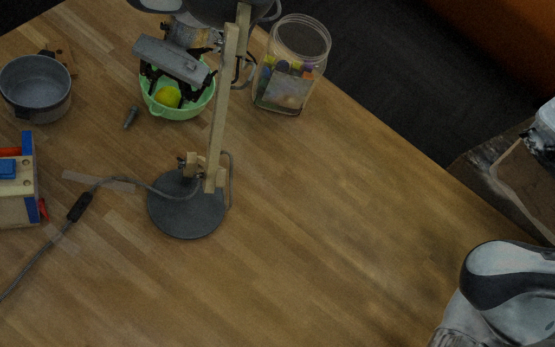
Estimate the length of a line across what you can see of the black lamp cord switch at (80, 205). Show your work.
Physical size ≈ 6.1 cm
Edge pixels: (70, 220), (90, 192)
Size in the image = √((90 - 70)² + (220 - 192)²) = 34 px
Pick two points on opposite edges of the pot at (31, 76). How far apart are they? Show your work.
Physical size ≈ 13.5 cm
Edge pixels: (25, 55), (48, 123)
Size in the image = √((48 - 25)² + (123 - 55)²) = 72 px
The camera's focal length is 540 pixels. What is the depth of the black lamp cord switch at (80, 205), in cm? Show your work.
Distance = focal length × physical size / size in the image = 540 × 6.1 / 34 = 96.9 cm
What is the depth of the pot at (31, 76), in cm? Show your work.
Distance = focal length × physical size / size in the image = 540 × 13.5 / 72 = 101.2 cm
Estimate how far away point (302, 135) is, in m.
1.191
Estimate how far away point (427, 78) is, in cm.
253.5
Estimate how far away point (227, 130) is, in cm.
114.1
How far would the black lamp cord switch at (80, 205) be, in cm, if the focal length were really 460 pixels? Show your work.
Distance = focal length × physical size / size in the image = 460 × 6.1 / 34 = 82.5 cm
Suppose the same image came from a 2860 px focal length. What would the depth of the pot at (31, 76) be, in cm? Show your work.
Distance = focal length × physical size / size in the image = 2860 × 13.5 / 72 = 536.2 cm
